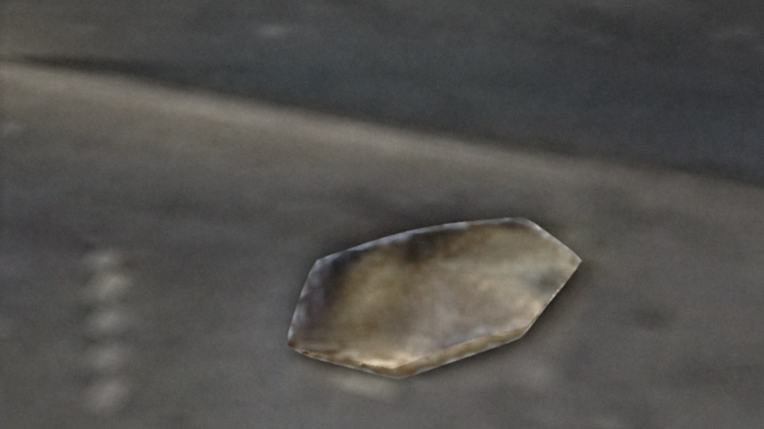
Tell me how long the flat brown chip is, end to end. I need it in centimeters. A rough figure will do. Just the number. 5
